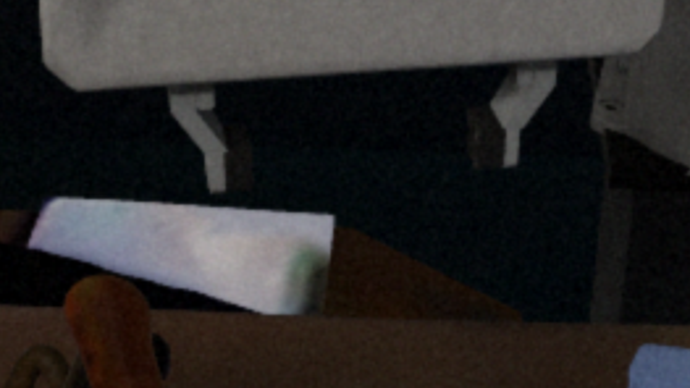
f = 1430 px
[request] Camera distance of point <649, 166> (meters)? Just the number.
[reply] 0.882
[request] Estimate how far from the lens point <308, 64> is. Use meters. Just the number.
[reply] 0.459
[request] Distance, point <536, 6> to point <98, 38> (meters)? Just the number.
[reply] 0.137
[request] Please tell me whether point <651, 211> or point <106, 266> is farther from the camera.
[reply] point <106, 266>
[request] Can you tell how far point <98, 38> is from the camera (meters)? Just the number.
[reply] 0.442
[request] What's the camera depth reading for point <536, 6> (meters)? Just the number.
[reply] 0.462
